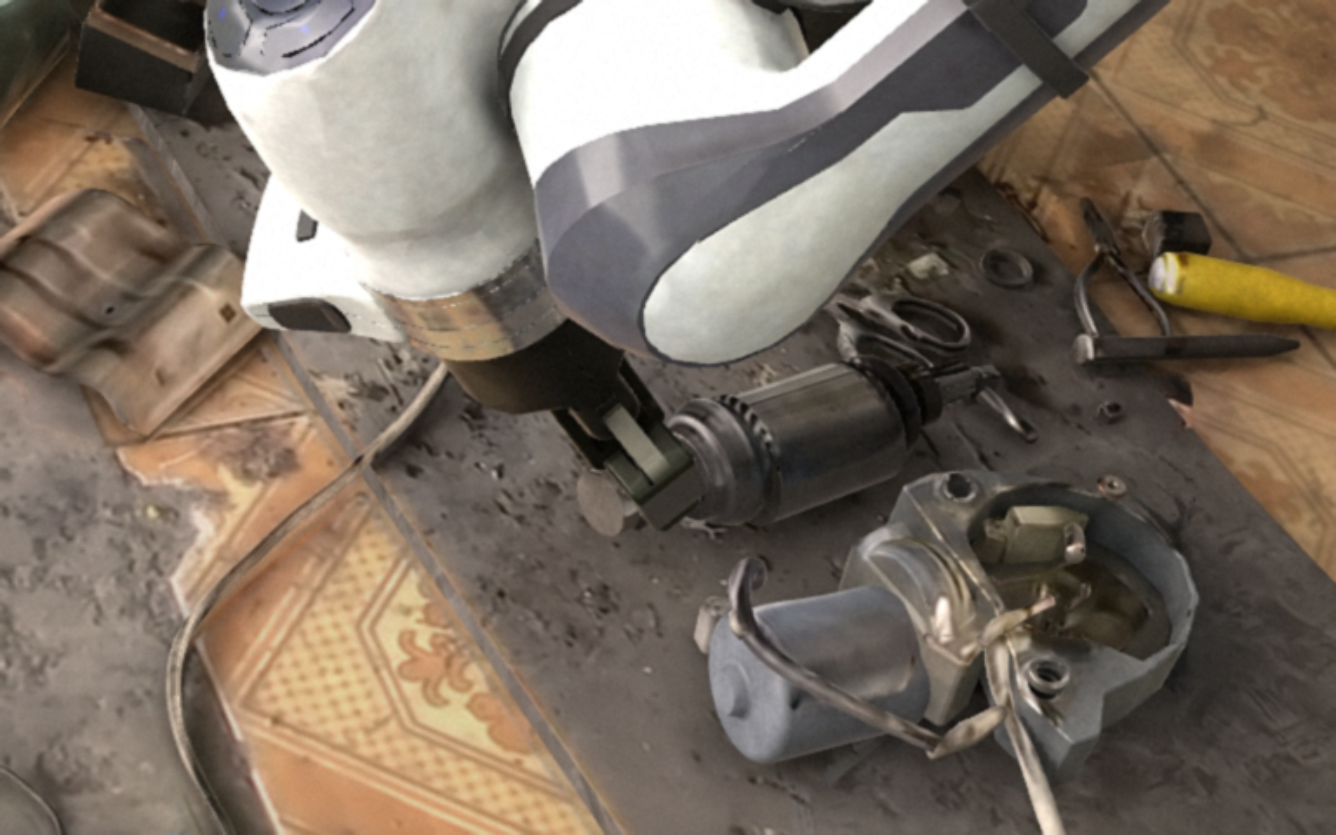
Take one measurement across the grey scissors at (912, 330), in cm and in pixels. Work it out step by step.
True size ≈ 6.4 cm
Edge pixels: (835, 321), (970, 338)
Size in the image = √((970 - 835)² + (338 - 321)²) = 136 px
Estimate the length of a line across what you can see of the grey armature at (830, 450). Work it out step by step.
True size ≈ 5.7 cm
Edge pixels: (809, 370), (843, 495)
Size in the image = √((843 - 809)² + (495 - 370)²) = 130 px
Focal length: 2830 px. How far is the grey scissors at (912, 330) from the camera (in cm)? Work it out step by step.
Depth = focal length · true size / size in the image = 2830 · 6.4 / 136 = 133.2 cm
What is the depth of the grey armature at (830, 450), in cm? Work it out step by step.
Depth = focal length · true size / size in the image = 2830 · 5.7 / 130 = 124.1 cm
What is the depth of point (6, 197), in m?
1.280
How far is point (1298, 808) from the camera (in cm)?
116.1
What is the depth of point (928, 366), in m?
1.300
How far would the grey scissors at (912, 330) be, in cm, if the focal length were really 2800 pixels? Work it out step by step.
Depth = focal length · true size / size in the image = 2800 · 6.4 / 136 = 131.8 cm
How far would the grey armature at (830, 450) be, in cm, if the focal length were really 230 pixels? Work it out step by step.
Depth = focal length · true size / size in the image = 230 · 5.7 / 130 = 10.1 cm
